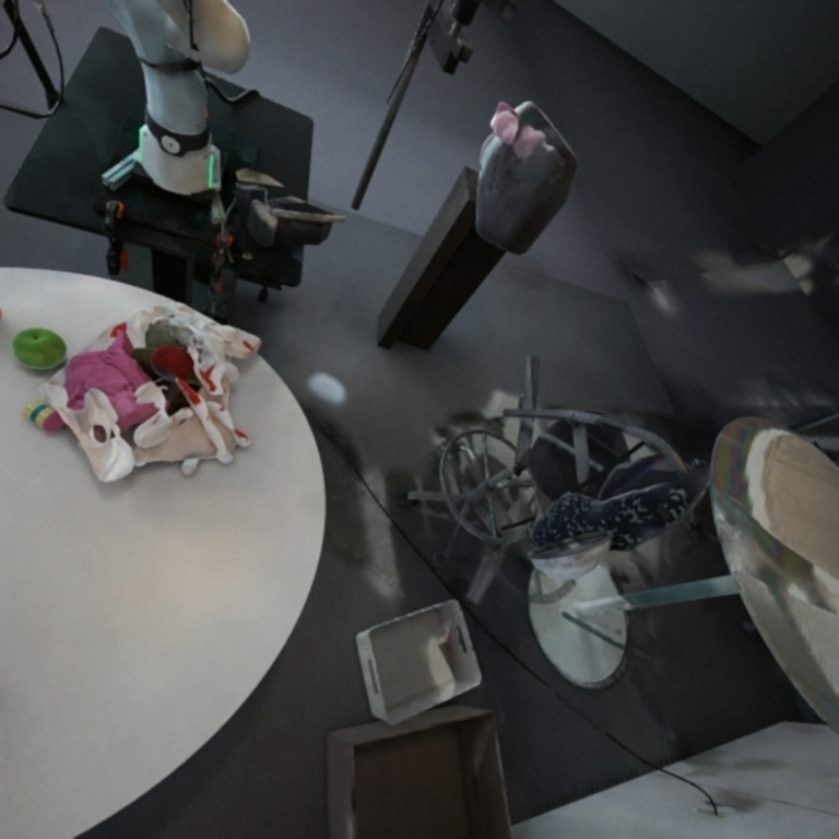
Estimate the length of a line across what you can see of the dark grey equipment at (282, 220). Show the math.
Real span ≈ 12.3 cm
Edge pixels: (276, 242), (291, 196)
Span in the image = √((291 - 276)² + (242 - 196)²) = 48 px
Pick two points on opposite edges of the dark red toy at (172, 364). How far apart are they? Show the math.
Real span ≈ 10.5 cm
Edge pixels: (144, 347), (190, 376)
Span in the image = √((190 - 144)² + (376 - 347)²) = 54 px
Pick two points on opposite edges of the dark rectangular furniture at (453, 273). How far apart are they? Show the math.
Real span ≈ 33.2 cm
Edge pixels: (415, 251), (478, 288)
Span in the image = √((478 - 415)² + (288 - 251)²) = 73 px
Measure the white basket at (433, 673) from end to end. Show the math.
Real span ≈ 40.4 cm
Edge pixels: (365, 681), (471, 646)
Span in the image = √((471 - 365)² + (681 - 646)²) = 112 px
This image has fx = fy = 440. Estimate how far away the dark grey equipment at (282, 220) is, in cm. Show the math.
Distance = focal length · real span / span in the image = 440 · 12.3 / 48 = 112.8 cm
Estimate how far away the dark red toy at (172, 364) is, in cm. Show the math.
Distance = focal length · real span / span in the image = 440 · 10.5 / 54 = 85.6 cm
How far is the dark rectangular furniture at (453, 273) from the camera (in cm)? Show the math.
Distance = focal length · real span / span in the image = 440 · 33.2 / 73 = 200.1 cm
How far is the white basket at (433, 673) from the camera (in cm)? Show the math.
Distance = focal length · real span / span in the image = 440 · 40.4 / 112 = 158.7 cm
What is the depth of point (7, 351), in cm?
82.9
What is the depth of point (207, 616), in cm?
78.0
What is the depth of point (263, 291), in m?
2.02
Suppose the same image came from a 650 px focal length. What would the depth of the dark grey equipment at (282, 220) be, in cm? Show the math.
Distance = focal length · real span / span in the image = 650 · 12.3 / 48 = 166.6 cm
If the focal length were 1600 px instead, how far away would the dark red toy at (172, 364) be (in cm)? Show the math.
Distance = focal length · real span / span in the image = 1600 · 10.5 / 54 = 311.1 cm
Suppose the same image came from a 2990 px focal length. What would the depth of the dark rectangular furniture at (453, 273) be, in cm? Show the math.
Distance = focal length · real span / span in the image = 2990 · 33.2 / 73 = 1359.8 cm
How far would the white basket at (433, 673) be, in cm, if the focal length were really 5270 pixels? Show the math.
Distance = focal length · real span / span in the image = 5270 · 40.4 / 112 = 1901.0 cm
